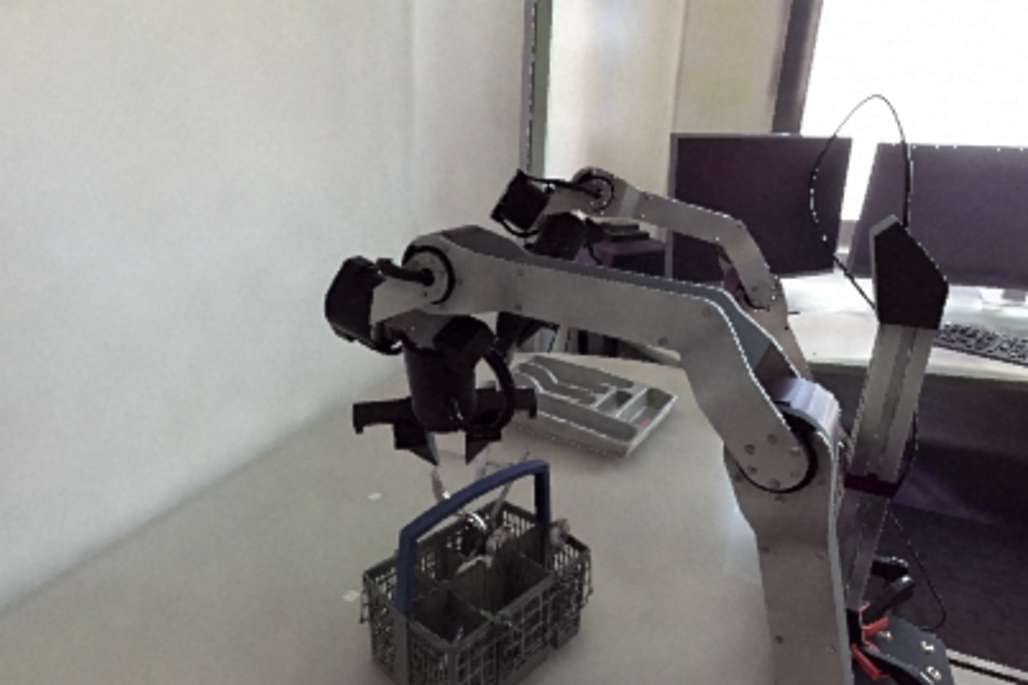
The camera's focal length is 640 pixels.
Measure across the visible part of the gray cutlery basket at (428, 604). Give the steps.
Physical size ≈ 23.6 cm
Opposite edges: (379, 669), (544, 545)
Size in the image = √((544 - 379)² + (669 - 545)²) = 206 px
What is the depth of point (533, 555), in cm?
78.1
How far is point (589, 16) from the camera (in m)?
1.801
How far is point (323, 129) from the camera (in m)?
1.185
